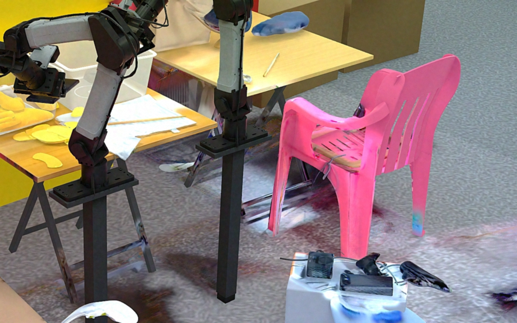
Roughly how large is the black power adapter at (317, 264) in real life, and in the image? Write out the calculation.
Real size ≈ 7.0 cm
Edge pixels: (307, 263), (333, 266)
Size in pixels = √((333 − 307)² + (266 − 263)²) = 26 px
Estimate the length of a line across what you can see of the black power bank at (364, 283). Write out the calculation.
Real size ≈ 14.2 cm
Edge pixels: (339, 282), (392, 286)
Size in pixels = √((392 − 339)² + (286 − 282)²) = 53 px
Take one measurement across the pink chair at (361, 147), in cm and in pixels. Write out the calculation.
Real size ≈ 51.4 cm
Edge pixels: (280, 129), (430, 163)
Size in pixels = √((430 − 280)² + (163 − 129)²) = 154 px
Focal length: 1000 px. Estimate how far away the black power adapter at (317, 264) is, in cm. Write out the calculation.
Depth = focal length × real size ÷ size in pixels = 1000 × 7.0 ÷ 26 = 269.2 cm
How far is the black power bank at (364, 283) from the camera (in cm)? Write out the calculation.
Depth = focal length × real size ÷ size in pixels = 1000 × 14.2 ÷ 53 = 267.9 cm
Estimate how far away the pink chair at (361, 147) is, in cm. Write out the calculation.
Depth = focal length × real size ÷ size in pixels = 1000 × 51.4 ÷ 154 = 333.8 cm
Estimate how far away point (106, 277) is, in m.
2.566
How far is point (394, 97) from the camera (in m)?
2.892
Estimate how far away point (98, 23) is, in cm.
221.6
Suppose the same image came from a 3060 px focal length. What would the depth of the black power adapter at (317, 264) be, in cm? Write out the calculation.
Depth = focal length × real size ÷ size in pixels = 3060 × 7.0 ÷ 26 = 823.8 cm
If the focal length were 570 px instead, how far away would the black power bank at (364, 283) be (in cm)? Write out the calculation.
Depth = focal length × real size ÷ size in pixels = 570 × 14.2 ÷ 53 = 152.7 cm
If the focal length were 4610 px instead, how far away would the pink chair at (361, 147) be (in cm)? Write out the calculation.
Depth = focal length × real size ÷ size in pixels = 4610 × 51.4 ÷ 154 = 1538.7 cm
